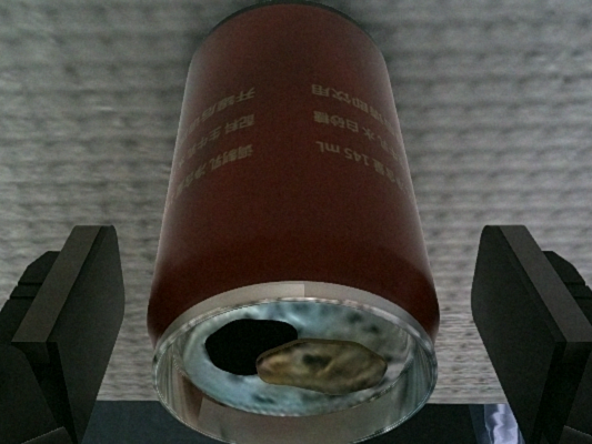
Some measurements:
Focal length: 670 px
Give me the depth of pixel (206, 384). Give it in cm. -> That's 12.1 cm.
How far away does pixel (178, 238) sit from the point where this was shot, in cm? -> Approximately 11.3 cm.
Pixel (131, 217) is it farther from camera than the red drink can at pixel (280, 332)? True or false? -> true
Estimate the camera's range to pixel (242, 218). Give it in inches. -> Close to 4.2 in.
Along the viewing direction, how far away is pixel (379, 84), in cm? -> The depth is 14.6 cm.
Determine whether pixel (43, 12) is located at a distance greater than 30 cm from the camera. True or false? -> false
